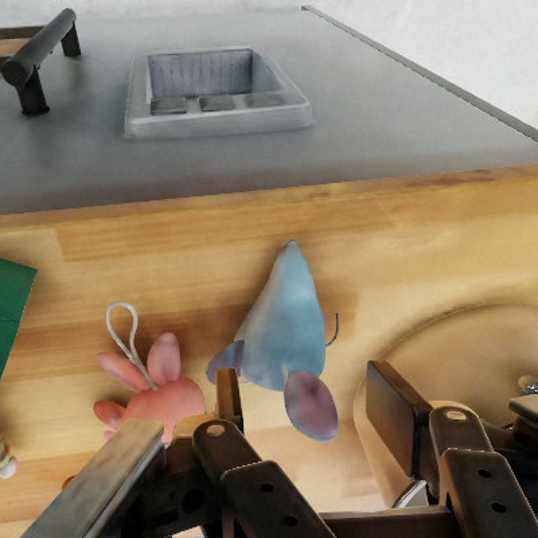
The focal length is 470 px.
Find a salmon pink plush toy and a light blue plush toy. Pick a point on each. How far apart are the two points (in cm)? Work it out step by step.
Salmon pink plush toy: pixel (171, 402), depth ~ 18.8 cm
Light blue plush toy: pixel (284, 361), depth ~ 17.6 cm
Offset in the image plane ~ 4.8 cm
Depth offset = 18.8 - 17.6 = 1.2 cm
Straight-line distance = sqrt(offset in the image plane**2 + depth offset**2) = sqrt(4.8**2 + 1.2**2) = 4.9 cm
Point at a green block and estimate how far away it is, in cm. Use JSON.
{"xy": [0, 296], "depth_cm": 15.4}
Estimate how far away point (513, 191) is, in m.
0.180
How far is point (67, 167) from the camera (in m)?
0.230
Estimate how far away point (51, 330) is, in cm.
19.2
